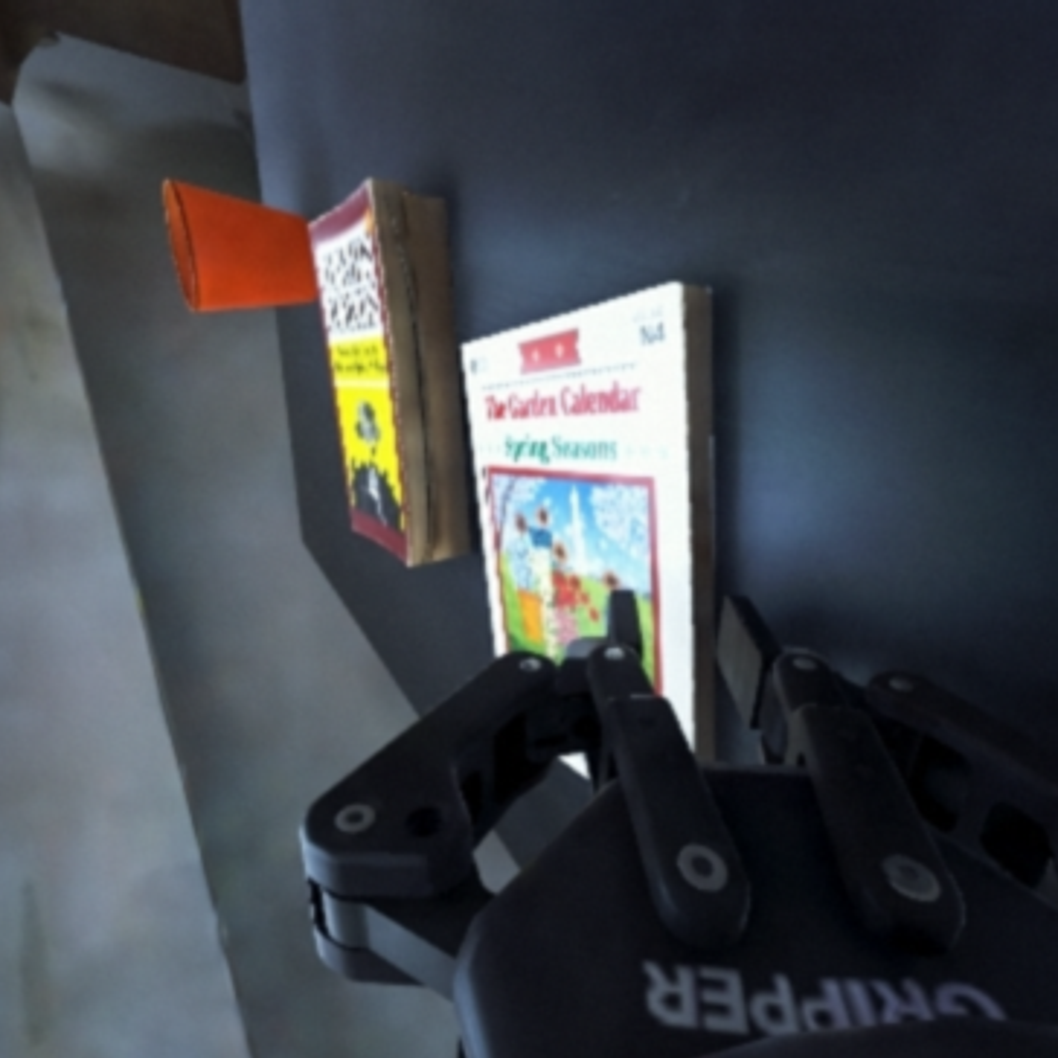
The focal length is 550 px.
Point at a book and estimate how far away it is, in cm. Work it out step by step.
Position in the image: (364, 329)
Edges: (358, 189), (383, 546)
Size in pixels = sqrt((383 - 358)^2 + (546 - 189)^2) = 358 px
True size: about 18.3 cm
Depth = focal length * true size / size in pixels = 550 * 18.3 / 358 = 28.1 cm
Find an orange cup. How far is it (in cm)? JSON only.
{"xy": [228, 274], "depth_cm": 36.1}
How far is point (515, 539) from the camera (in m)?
0.251
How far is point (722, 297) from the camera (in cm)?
15.7
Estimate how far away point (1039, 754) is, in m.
0.096
